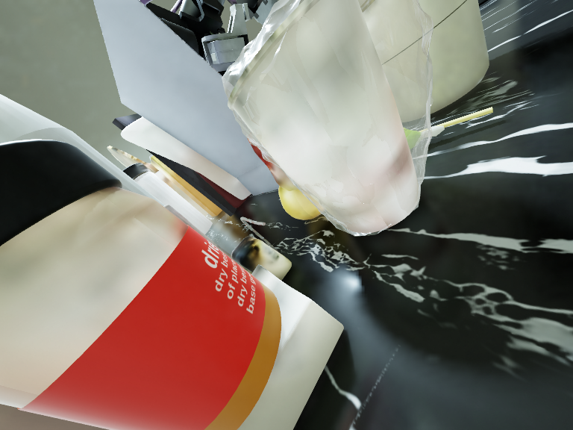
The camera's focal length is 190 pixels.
The estimated depth of the thin pale yellow stick seen at [439, 128] from the camera is 6.3in.
The estimated depth of the spot at pixel [498, 411] from the camera is 2.4in.
The estimated depth of the spot at pixel [491, 69] from the camera is 7.6in.
The estimated depth of the spot at pixel [446, 204] from the camera is 4.8in.
The estimated depth of the translucent plastic bag seen at [339, 130] from the camera is 3.8in.
The estimated depth of the spot at pixel [541, 68] from the camera is 6.0in.
The scene depth at the spot at pixel [501, 328] is 2.9in.
